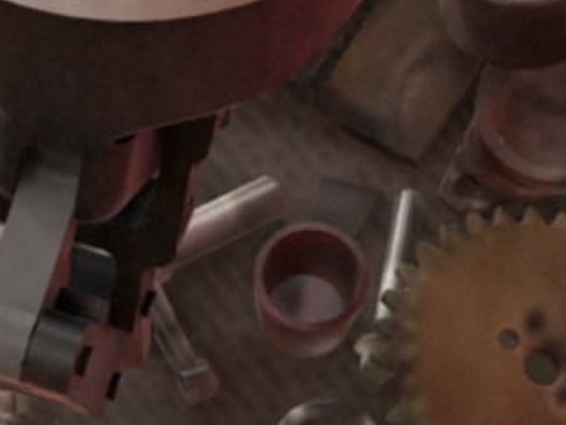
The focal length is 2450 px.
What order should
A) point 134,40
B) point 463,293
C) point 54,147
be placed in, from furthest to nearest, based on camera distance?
1. point 463,293
2. point 54,147
3. point 134,40

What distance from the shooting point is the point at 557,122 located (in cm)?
53.0

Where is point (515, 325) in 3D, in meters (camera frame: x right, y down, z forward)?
(0.048, 0.023, 0.505)

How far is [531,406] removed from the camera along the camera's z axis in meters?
0.499

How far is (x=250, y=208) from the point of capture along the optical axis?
1.673 feet

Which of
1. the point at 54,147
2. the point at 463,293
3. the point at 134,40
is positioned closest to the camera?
the point at 134,40

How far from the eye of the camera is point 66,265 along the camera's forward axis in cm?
37.7

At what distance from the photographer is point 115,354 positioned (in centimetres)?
40.8

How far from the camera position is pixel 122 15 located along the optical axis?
30.1cm

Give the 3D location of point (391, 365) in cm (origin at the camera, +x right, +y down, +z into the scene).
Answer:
(2.2, 3.1, 49.5)

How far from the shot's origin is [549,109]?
531mm

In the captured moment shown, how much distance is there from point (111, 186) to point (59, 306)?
24 millimetres

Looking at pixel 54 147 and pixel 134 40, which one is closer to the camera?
pixel 134 40

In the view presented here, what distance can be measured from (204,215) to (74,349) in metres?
0.149

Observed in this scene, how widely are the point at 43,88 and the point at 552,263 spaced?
0.641ft

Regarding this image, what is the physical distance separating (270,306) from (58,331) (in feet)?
0.431

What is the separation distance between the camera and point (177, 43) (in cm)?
32.5

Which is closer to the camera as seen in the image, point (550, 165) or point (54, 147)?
point (54, 147)

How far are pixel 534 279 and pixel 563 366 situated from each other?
0.019 metres

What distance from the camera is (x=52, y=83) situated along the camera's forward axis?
33.8 centimetres

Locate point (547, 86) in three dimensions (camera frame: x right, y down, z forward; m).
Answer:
(0.057, -0.027, 0.534)
